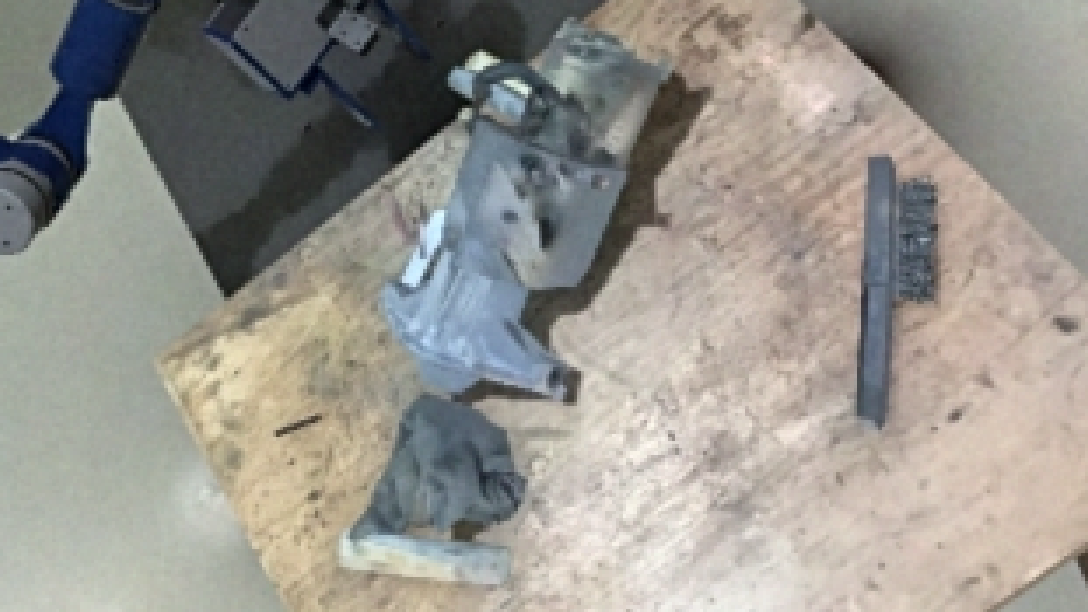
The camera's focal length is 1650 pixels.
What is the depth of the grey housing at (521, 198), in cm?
134.7
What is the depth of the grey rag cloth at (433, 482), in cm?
141.6
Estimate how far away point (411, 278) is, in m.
1.480
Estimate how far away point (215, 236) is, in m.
1.760
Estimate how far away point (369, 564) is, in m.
1.352
